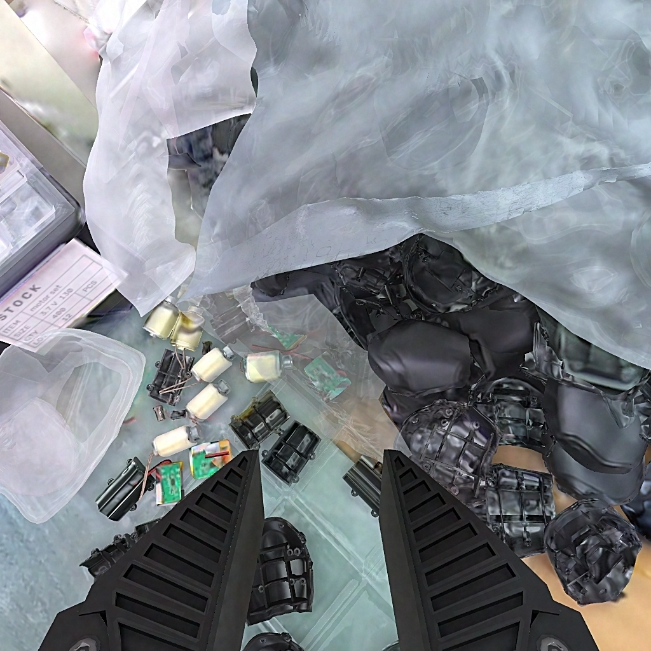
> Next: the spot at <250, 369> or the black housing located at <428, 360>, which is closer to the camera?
The black housing located at <428, 360>.
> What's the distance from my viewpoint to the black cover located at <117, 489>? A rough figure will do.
0.28 meters.
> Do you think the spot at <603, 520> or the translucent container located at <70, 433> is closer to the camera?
The spot at <603, 520>.
